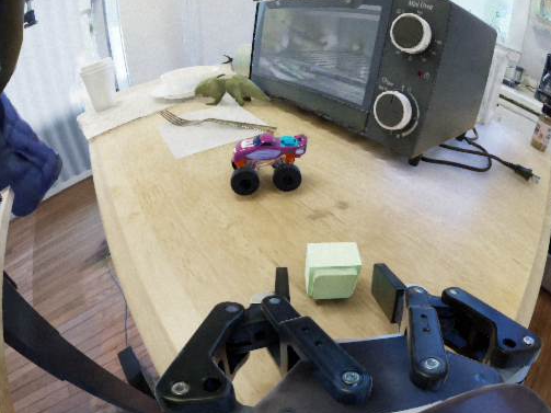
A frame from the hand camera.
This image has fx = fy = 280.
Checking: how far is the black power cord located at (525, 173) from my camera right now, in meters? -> Relative to the camera, the black power cord located at (525, 173) sits at a depth of 0.282 meters.
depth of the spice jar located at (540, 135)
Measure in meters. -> The spice jar located at (540, 135) appears at a camera distance of 0.376 meters.
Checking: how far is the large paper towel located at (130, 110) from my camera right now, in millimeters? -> The large paper towel located at (130, 110) lies at roughly 519 millimeters from the camera.
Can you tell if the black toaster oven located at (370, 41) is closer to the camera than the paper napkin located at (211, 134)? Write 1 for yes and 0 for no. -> 1
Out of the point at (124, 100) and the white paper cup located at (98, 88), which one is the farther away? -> Seen from the camera, of the point at (124, 100) and the white paper cup located at (98, 88) the further one is the point at (124, 100).
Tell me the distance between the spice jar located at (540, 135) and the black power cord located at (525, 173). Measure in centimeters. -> Straight-line distance, the spice jar located at (540, 135) to the black power cord located at (525, 173): 24.1 centimeters.
